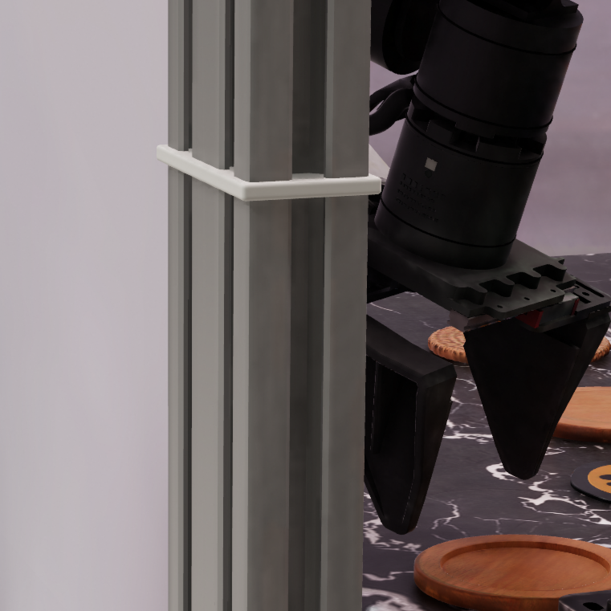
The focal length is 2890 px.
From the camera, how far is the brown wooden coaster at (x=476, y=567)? Estimated at 46.3 inches.
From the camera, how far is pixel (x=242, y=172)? Close to 25.8 inches.
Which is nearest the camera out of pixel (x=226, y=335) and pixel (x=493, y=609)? Pixel (x=226, y=335), I think.
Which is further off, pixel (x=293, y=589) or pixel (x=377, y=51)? Pixel (x=377, y=51) is farther.
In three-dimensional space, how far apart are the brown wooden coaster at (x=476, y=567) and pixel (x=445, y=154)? It comes to 6.7 inches.
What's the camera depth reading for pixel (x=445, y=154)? Its depth is about 45.0 inches.
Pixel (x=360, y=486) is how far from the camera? Roughly 26.6 inches.
